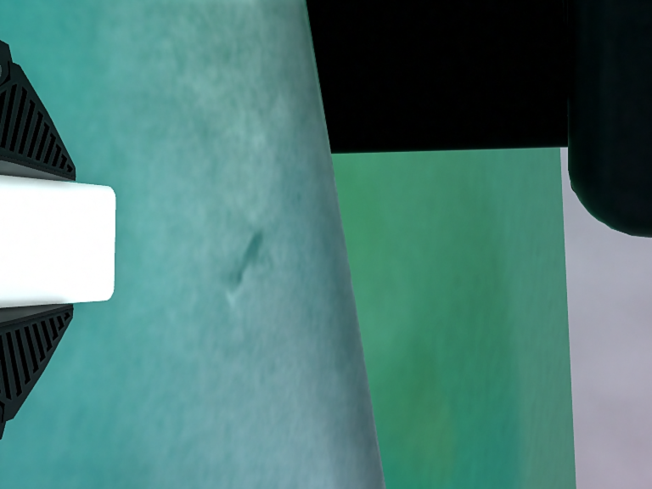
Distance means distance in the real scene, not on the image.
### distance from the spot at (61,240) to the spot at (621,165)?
23.7 cm.

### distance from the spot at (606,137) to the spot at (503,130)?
21.6 cm.

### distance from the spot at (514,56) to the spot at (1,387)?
42.6 cm.

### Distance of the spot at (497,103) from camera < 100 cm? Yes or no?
Yes.

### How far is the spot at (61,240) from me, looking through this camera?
19.5 cm.

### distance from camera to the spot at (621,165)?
28.6 cm.

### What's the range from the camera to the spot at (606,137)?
28.7 cm.

